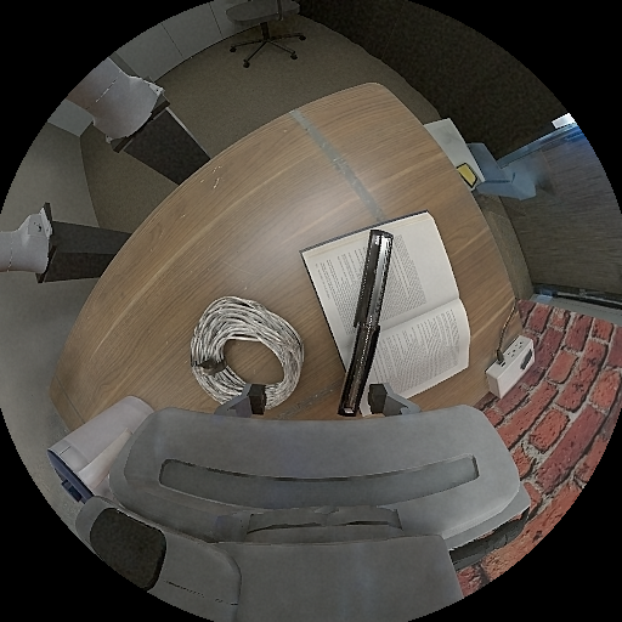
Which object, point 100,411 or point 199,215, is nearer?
point 199,215

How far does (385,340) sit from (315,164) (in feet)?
1.021

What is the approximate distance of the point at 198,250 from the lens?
0.340m

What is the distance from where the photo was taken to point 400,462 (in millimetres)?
77

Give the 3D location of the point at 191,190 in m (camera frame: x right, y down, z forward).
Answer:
(-0.214, -0.216, 0.321)

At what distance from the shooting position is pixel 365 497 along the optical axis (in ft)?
0.211

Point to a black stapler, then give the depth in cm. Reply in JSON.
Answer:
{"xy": [368, 327], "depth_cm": 30.9}

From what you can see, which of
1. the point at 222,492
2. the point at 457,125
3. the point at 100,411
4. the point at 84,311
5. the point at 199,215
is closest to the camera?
the point at 222,492

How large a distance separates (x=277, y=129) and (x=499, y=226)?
1.704 m

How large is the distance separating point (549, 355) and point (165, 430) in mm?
698

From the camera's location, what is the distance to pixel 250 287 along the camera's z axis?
1.151 ft

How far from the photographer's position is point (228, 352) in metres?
0.368

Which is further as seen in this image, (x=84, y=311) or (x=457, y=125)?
(x=457, y=125)

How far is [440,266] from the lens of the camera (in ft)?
1.080

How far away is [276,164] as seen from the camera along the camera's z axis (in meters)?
0.318

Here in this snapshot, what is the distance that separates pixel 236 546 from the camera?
32mm

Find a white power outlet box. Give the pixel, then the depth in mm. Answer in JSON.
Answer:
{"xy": [499, 379], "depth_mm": 338}

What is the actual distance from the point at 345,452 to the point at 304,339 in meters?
0.281

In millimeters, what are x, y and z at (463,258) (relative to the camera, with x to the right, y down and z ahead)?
(286, -99, 345)

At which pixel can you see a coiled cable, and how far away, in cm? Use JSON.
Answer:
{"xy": [258, 327], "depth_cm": 31.4}
